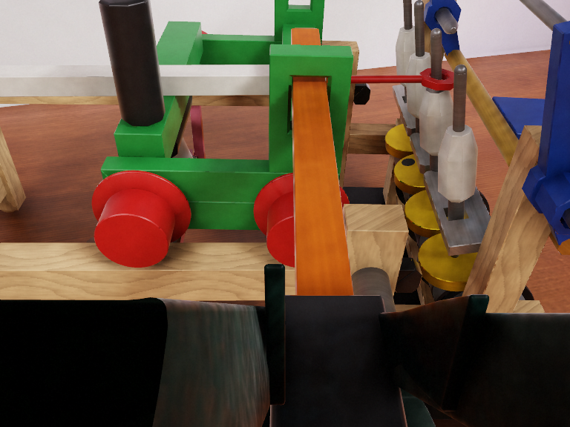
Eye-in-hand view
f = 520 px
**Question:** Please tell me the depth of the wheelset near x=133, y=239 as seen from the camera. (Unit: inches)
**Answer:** 6.6

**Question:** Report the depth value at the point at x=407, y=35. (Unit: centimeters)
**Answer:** 25.2

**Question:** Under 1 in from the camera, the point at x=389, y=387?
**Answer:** no

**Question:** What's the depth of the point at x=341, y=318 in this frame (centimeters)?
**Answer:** 8.0

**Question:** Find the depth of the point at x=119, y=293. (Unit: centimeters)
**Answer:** 18.3

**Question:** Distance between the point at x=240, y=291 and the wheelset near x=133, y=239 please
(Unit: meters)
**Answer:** 0.041

